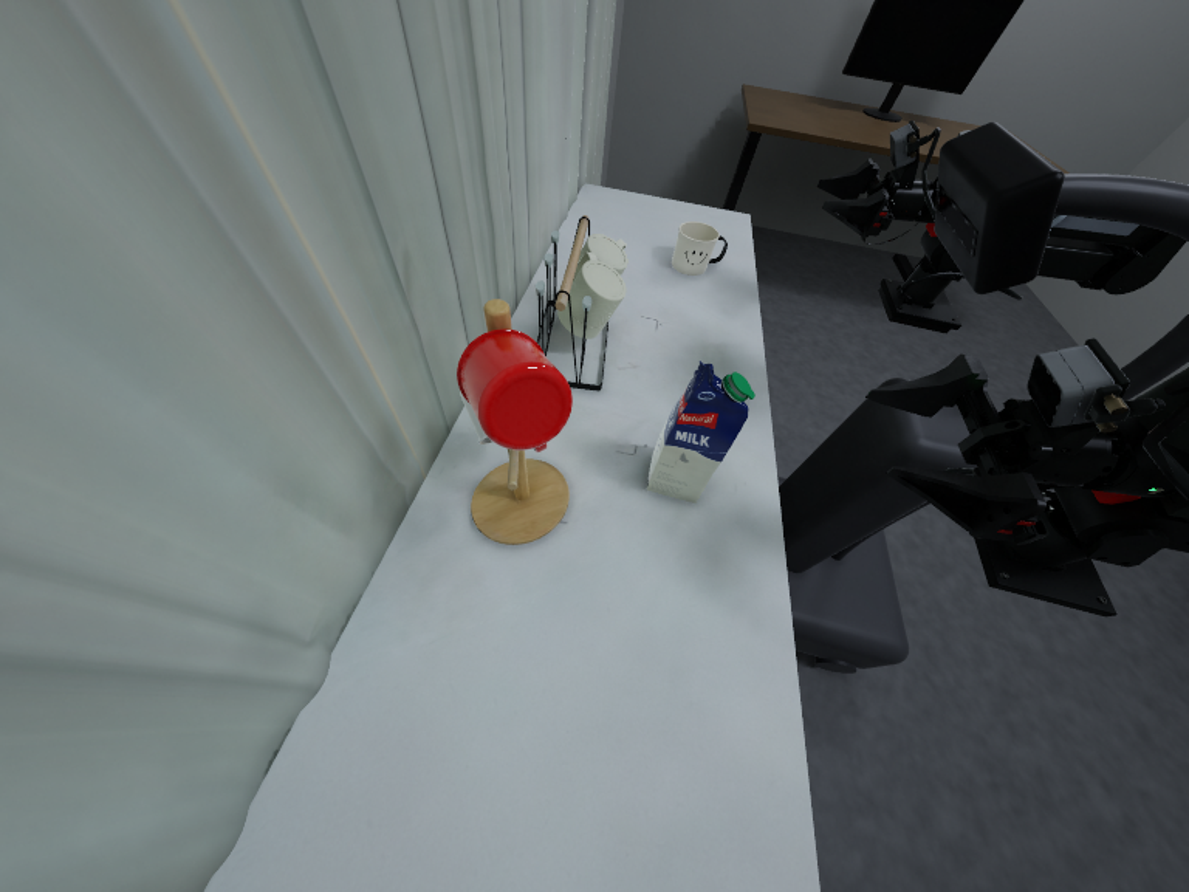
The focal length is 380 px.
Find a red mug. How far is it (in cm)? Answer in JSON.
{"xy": [514, 408], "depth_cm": 25.4}
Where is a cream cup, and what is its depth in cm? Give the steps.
Location: (688, 250)
Edges: (695, 275), (705, 224)
Span in pixels = √((705 − 695)² + (275 − 224)²) = 52 px
Physical span ≈ 12.2 cm
Depth = focal length × physical span / span in pixels = 380 × 12.2 / 52 = 89.2 cm
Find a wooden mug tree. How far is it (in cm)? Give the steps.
Location: (517, 493)
Edges: (491, 540), (549, 463)
Span in pixels = √((549 − 491)² + (540 − 463)²) = 96 px
Physical span ≈ 13.7 cm
Depth = focal length × physical span / span in pixels = 380 × 13.7 / 96 = 54.2 cm
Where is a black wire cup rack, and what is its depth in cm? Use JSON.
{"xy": [548, 259], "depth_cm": 59.8}
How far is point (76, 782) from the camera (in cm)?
21.8
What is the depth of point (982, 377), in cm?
33.6
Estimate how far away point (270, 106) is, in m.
0.24
